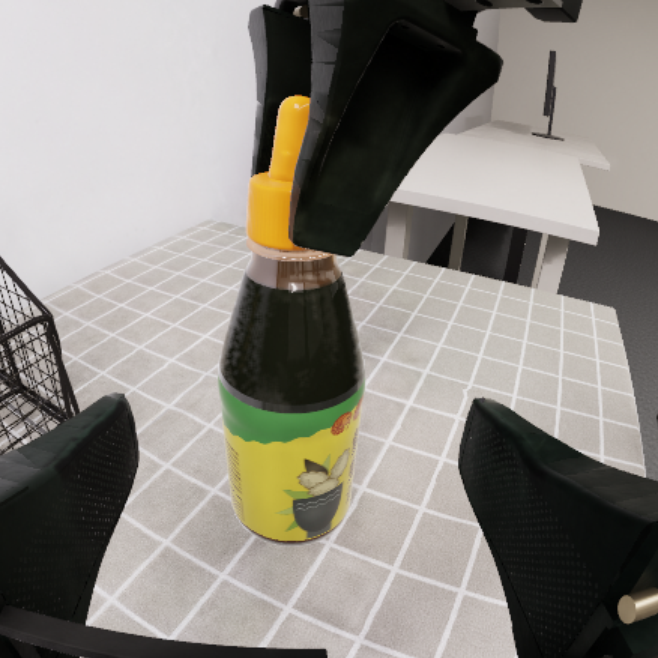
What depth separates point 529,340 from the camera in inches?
17.66

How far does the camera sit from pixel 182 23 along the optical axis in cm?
53.3

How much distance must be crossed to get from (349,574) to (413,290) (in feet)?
1.18

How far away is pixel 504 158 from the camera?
57.12 inches

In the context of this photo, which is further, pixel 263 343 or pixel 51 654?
pixel 263 343

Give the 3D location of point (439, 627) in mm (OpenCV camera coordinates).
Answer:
(56, 151, 204)

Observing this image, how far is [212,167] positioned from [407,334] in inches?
17.37

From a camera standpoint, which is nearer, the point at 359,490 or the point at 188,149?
the point at 359,490

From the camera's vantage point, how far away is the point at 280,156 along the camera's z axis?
0.13 m

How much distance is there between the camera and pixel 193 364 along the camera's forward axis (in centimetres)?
39.1

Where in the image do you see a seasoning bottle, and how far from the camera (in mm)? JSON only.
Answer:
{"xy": [302, 364], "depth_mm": 151}

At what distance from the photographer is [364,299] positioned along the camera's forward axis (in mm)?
509

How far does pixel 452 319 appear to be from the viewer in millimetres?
480

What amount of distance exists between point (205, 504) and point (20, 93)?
0.42 m

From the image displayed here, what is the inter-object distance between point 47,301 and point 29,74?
0.808ft

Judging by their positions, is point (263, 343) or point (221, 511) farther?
point (221, 511)

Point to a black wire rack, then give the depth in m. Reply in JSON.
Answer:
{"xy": [15, 388], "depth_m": 0.269}

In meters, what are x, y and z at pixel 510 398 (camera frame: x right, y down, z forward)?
(0.147, 0.058, 0.368)

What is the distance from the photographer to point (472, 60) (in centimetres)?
10.5
